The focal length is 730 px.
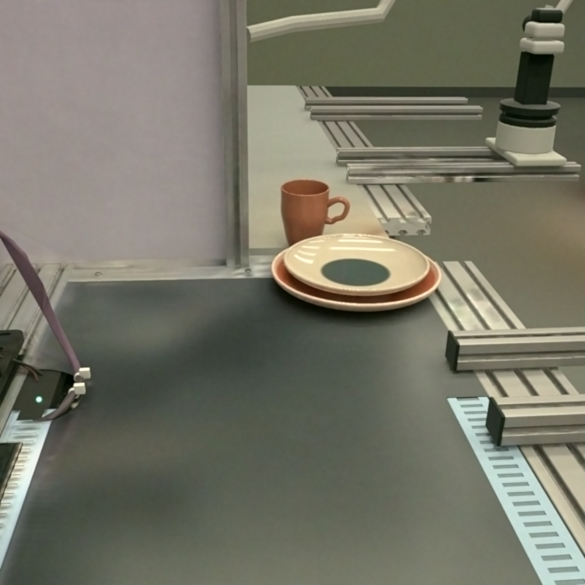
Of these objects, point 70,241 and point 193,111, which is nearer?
point 193,111

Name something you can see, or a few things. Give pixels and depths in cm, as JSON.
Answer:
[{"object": "cream plate", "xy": [368, 274], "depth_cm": 90.0}, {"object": "terracotta mug", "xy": [309, 216], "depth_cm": 97.8}]

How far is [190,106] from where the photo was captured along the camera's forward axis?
2.947 ft

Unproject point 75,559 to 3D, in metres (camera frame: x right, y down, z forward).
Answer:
(-0.147, 0.182, 0.499)

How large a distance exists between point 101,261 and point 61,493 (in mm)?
460

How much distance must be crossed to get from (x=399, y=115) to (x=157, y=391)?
1307mm

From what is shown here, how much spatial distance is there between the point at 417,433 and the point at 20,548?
1.078 feet

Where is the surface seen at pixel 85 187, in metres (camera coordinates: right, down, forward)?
(-0.262, -0.133, 0.930)

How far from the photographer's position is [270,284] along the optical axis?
36.02 inches

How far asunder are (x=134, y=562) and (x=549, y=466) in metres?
0.34

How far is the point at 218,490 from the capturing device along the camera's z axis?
565 mm

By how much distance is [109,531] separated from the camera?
1.716 feet

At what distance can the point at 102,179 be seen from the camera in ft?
3.04

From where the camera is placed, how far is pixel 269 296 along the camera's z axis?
882 millimetres

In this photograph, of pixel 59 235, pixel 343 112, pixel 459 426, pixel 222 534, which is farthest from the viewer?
pixel 343 112

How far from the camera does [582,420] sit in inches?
24.09

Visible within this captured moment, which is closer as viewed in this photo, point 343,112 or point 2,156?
point 2,156

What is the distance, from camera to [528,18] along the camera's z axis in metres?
1.32
